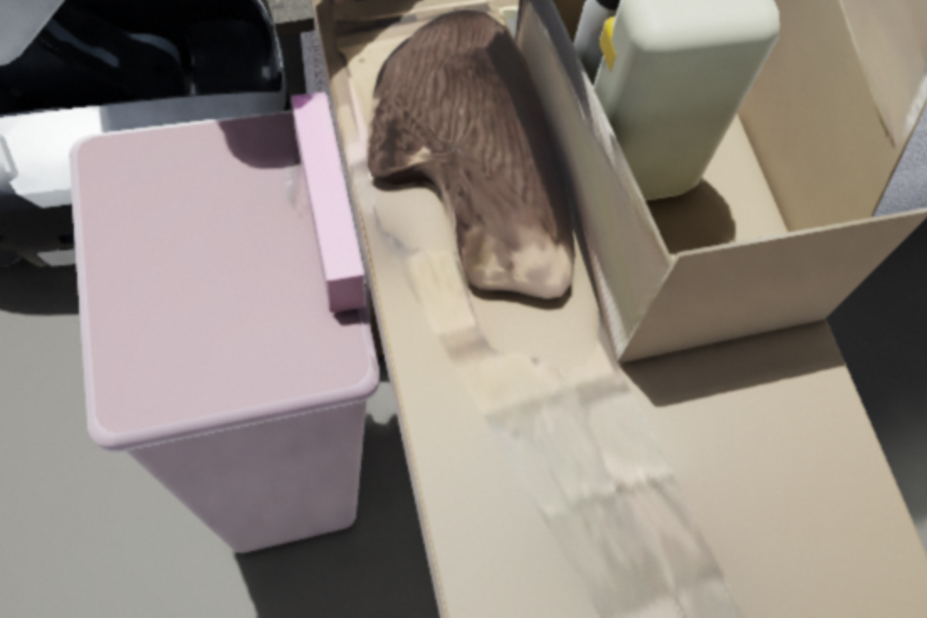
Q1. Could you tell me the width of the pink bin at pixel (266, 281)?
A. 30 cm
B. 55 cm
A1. A. 30 cm

